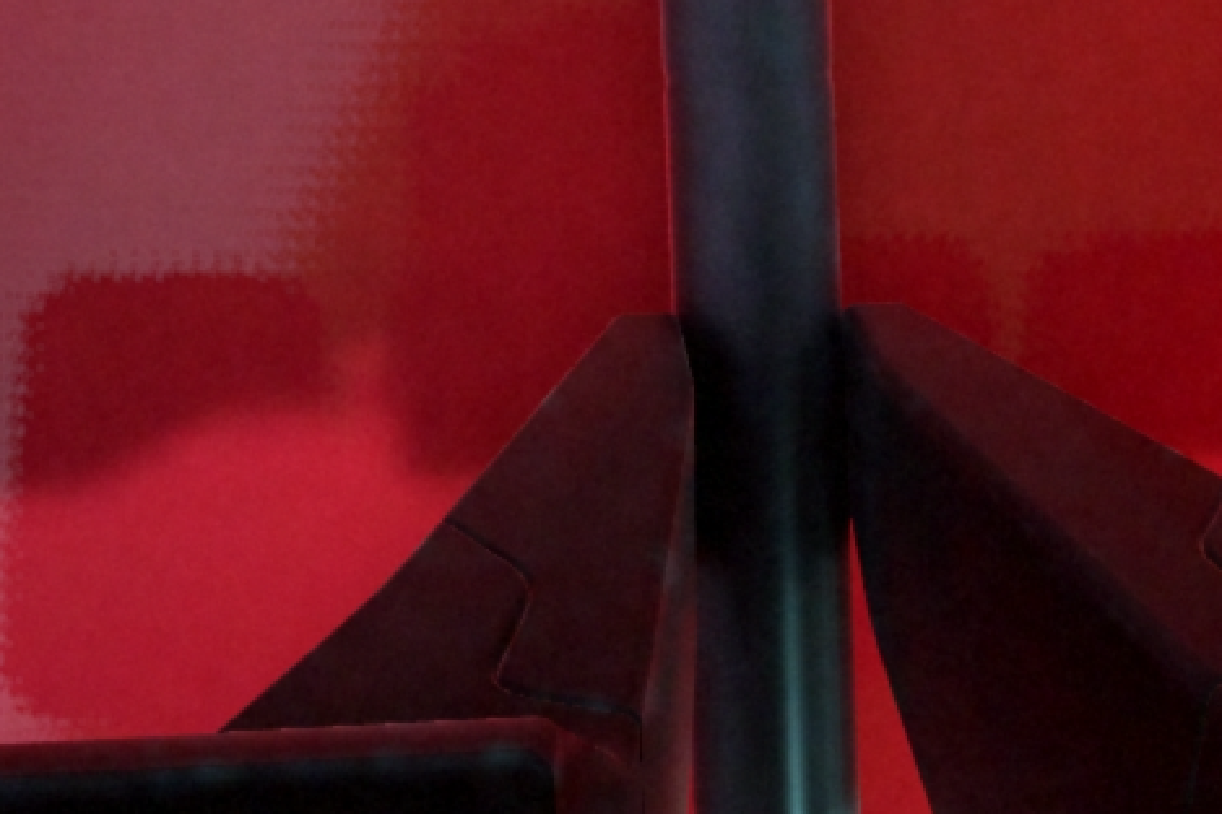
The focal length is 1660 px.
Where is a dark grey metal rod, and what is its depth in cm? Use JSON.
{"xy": [750, 599], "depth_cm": 10.4}
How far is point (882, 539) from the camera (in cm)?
9.7
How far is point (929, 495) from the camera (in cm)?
8.8
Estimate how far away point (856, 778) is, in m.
0.108
